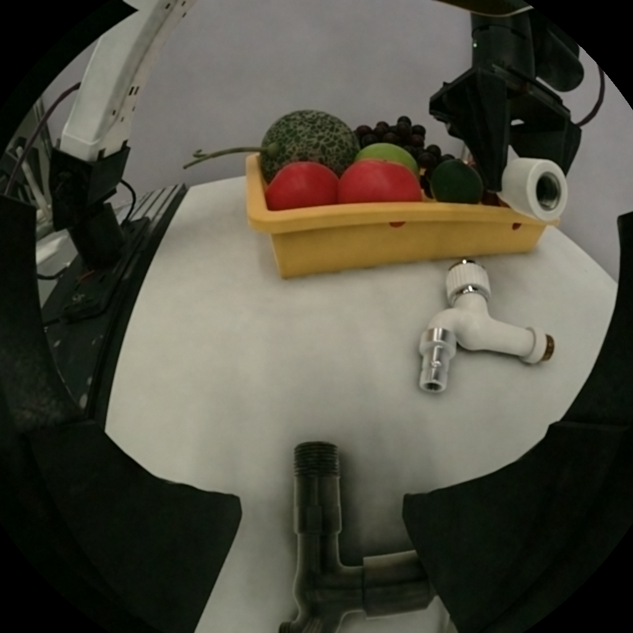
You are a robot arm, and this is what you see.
Measure the straight-line distance from the yellow tray located at x=352, y=227 to the white water faucet located at x=437, y=339. Roughly 10.3 centimeters.
How far does the camera sit from the white pipe fitting located at x=530, y=185? Roughly 9.4 centimeters from the viewpoint.
what depth is the yellow tray located at x=352, y=227 at It's 18.7 centimeters away.
Report the depth value at the dark metal water faucet located at x=318, y=463. The dark metal water faucet located at x=318, y=463 sits about 9.7 centimeters away.
Pixel x=314, y=98 is how far from the camera? About 41.0 centimeters.
If you stretched a string from the dark metal water faucet located at x=318, y=463 straight to the white pipe fitting located at x=530, y=185, how long would it be? About 17.5 centimeters, straight-line.
depth check: the white water faucet located at x=437, y=339 vs pixel x=385, y=467, which is farther My answer is the white water faucet located at x=437, y=339.
Looking at this photo, what's the depth of pixel x=240, y=446? It's about 12.1 centimeters away.
